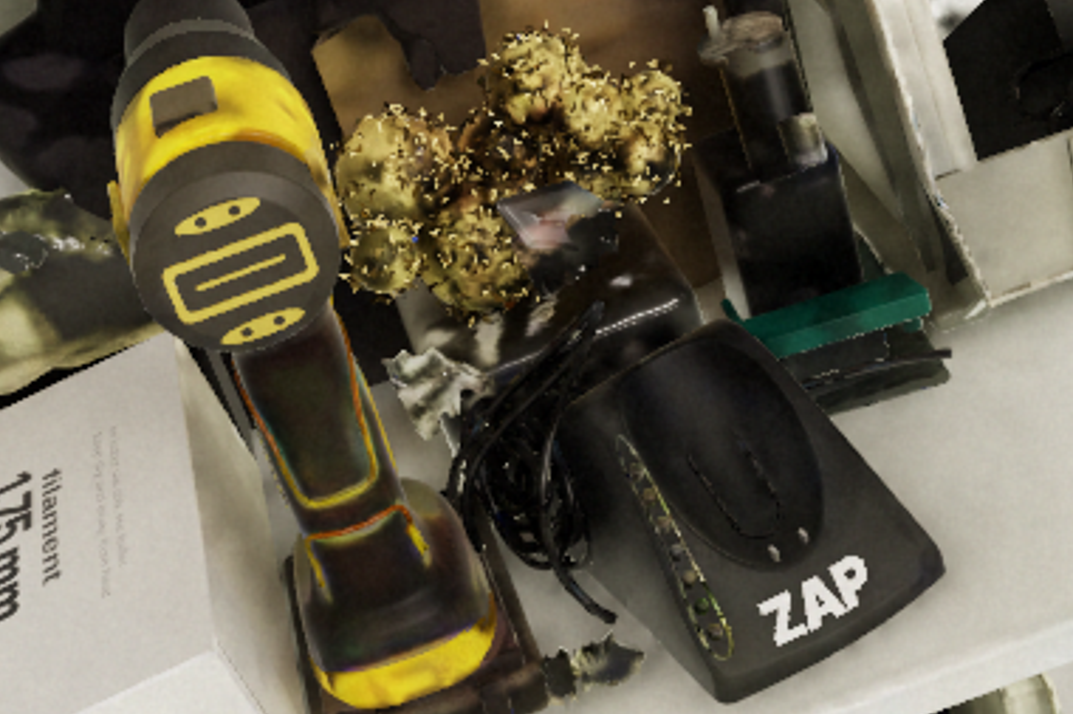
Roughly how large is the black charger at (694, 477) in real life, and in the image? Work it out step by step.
Actual span ≈ 11.2 cm
Endpoints: (610, 378), (841, 650)
Span in pixels = √((841 - 610)² + (650 - 378)²) = 357 px
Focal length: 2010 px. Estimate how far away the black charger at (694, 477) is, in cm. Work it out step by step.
Depth = focal length × actual span / span in pixels = 2010 × 11.2 / 357 = 63.1 cm
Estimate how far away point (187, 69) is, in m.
0.563
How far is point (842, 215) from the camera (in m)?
0.707
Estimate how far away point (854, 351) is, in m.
0.717
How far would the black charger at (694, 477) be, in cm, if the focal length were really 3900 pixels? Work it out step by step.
Depth = focal length × actual span / span in pixels = 3900 × 11.2 / 357 = 122.4 cm
